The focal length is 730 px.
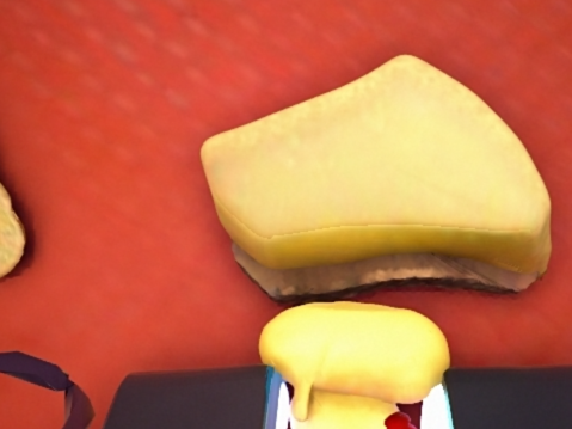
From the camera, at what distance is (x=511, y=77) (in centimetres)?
15.7

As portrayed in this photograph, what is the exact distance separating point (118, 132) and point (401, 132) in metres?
0.064

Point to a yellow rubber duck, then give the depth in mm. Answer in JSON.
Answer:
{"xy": [381, 366], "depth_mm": 120}

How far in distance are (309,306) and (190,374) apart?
24 mm

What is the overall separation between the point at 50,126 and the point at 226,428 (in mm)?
82

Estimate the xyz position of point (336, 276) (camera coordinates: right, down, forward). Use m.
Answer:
(0.010, 0.012, 0.145)

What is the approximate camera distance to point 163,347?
152 mm

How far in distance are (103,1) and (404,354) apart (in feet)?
0.337

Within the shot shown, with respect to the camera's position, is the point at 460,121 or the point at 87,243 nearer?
the point at 460,121

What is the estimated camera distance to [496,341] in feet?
0.488

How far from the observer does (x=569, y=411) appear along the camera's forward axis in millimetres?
115

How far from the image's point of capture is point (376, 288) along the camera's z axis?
0.148m

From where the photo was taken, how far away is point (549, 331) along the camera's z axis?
0.148 meters

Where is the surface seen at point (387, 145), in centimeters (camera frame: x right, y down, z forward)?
(1.8, -1.2, 13.0)

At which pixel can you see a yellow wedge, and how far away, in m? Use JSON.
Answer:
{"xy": [428, 178], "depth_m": 0.129}

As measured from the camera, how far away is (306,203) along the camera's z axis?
0.427 feet

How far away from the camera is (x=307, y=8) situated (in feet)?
0.531
